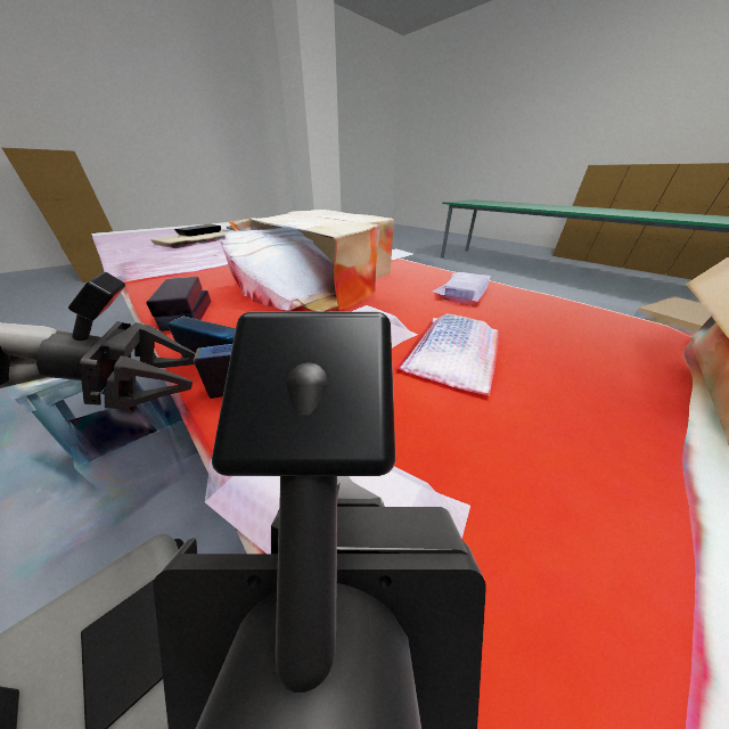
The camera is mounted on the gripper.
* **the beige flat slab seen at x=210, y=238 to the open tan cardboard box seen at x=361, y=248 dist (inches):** 40.2
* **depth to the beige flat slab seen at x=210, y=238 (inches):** 50.8
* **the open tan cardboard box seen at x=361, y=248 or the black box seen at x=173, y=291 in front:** black box
